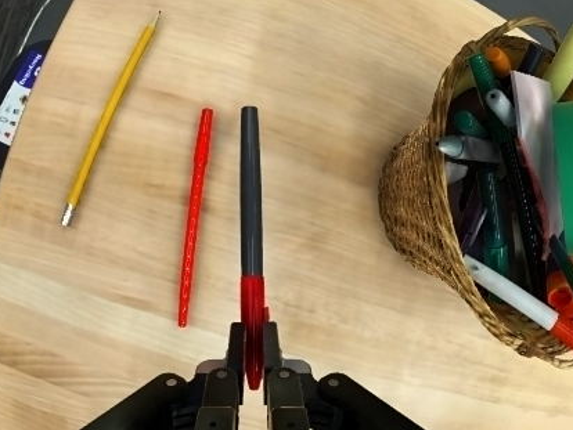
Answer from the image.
How far does the spot at pixel x=191, y=83 lie from the point of view of this shot? Answer in a sentence.
The image puts the spot at pixel x=191, y=83 at a depth of 10.8 in.
In this picture, how far from the camera is the spot at pixel x=310, y=29? Answer in a sentence.
Seen from the camera, the spot at pixel x=310, y=29 lies at a depth of 11.5 in.
Quick one: depth of the spot at pixel x=280, y=286? Answer in a sentence.
Seen from the camera, the spot at pixel x=280, y=286 lies at a depth of 10.8 in.
